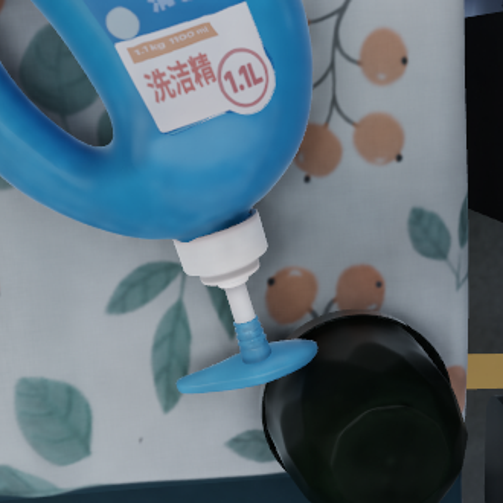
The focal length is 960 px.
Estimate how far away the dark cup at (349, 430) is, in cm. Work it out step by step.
Actual size ≈ 7.2 cm
Opposite edges: (283, 464), (447, 382)
Size in the image = sqrt((447 - 283)^2 + (464 - 382)^2) = 183 px
Depth = focal length * actual size / size in the image = 960 * 7.2 / 183 = 37.8 cm
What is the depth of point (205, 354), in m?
0.422
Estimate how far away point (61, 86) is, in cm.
39.1
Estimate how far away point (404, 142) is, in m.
0.404
